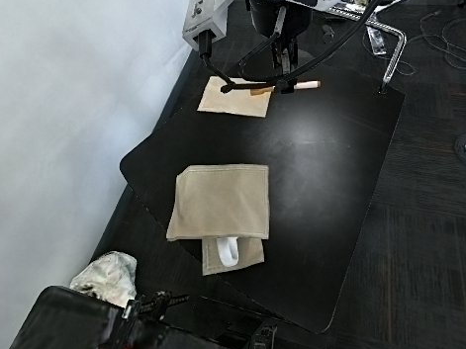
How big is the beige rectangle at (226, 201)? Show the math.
True size ≈ 14.5 cm
Edges: (175, 203), (269, 201)
Size in pixels = √((269 - 175)² + (203 - 201)²) = 94 px
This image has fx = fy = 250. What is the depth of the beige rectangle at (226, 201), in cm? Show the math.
Distance from the camera = focal length · true size / size in pixels = 250 · 14.5 / 94 = 38.6 cm
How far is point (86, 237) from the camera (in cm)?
127.1
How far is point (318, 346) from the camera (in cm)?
107.0
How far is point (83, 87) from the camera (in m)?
1.148
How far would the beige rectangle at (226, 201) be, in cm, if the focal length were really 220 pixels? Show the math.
Distance from the camera = focal length · true size / size in pixels = 220 · 14.5 / 94 = 33.9 cm
